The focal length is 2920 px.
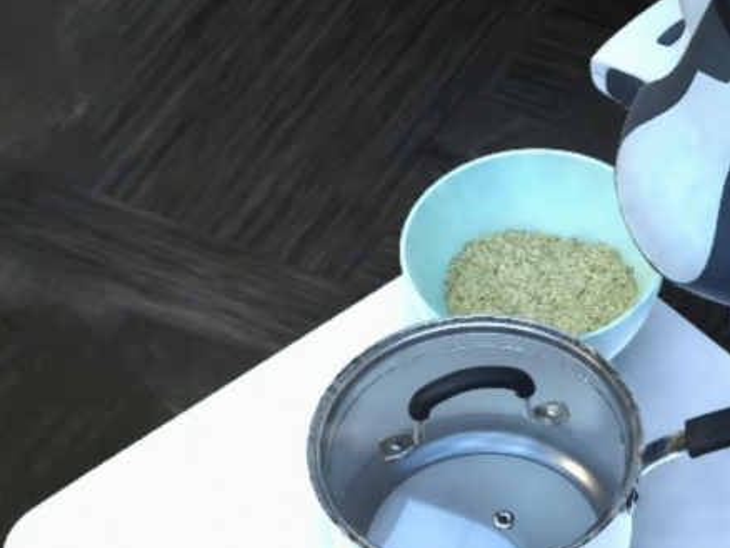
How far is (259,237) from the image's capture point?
2.62 metres

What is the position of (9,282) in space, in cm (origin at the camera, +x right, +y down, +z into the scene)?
(-31.8, 0.7, 260.9)

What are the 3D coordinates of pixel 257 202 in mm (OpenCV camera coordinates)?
(-98, -65, 2649)

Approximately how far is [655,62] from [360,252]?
1277 mm

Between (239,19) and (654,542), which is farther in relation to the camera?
(239,19)

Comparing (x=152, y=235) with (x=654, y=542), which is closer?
(x=654, y=542)

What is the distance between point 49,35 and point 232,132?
23.4 centimetres

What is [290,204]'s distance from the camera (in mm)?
2644

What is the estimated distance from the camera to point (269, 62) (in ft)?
9.09

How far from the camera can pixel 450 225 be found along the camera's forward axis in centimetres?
168.9

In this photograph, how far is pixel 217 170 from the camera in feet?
8.79

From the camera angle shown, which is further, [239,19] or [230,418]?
[239,19]

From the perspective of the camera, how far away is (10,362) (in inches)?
100.20

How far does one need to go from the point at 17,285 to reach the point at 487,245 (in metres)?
0.98

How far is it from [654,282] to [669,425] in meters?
0.09

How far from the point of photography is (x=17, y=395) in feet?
8.26

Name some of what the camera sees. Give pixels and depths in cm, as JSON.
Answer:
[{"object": "glass pot lid", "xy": [432, 463], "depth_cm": 149.2}, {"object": "light blue bowl", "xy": [514, 204], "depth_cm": 170.1}]

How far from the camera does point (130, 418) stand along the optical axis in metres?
2.49
